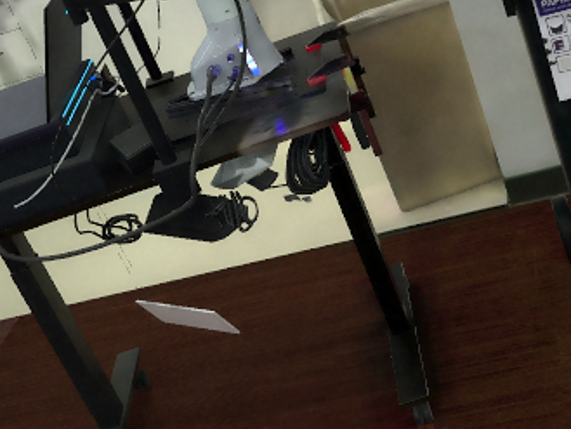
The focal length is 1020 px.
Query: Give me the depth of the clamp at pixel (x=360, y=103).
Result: 2.20 meters.
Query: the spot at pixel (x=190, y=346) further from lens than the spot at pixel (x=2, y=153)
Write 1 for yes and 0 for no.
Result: 1
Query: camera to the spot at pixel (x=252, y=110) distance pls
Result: 2.18 meters.
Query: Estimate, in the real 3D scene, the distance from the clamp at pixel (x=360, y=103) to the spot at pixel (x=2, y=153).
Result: 0.74 meters.
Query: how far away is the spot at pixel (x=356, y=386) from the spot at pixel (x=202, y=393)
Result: 0.47 meters.
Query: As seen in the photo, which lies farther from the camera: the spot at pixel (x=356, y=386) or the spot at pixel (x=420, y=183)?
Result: The spot at pixel (x=420, y=183).
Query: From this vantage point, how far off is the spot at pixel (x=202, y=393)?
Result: 2.85 meters.
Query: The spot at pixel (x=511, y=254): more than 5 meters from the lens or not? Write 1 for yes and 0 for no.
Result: 0
